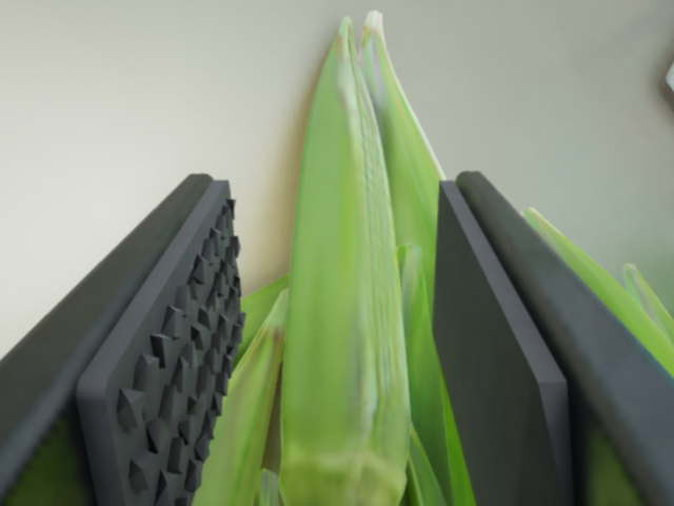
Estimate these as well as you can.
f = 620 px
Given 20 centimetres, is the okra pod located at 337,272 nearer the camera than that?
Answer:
yes
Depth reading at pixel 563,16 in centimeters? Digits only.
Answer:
26.6
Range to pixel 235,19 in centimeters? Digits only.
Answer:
16.8
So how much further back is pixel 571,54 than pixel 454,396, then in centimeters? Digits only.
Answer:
18.3
